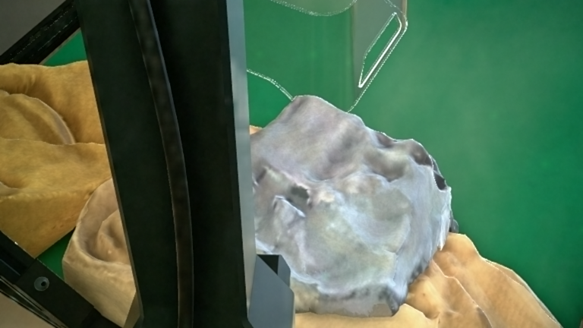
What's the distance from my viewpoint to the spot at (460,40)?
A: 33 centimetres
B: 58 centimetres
B: 58 centimetres
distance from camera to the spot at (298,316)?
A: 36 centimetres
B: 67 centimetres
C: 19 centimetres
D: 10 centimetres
A: 36 centimetres
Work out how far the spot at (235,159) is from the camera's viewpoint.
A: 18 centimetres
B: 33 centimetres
A: 18 centimetres
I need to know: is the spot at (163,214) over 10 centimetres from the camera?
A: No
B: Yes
B: Yes
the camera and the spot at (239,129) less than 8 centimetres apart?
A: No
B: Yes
A: No
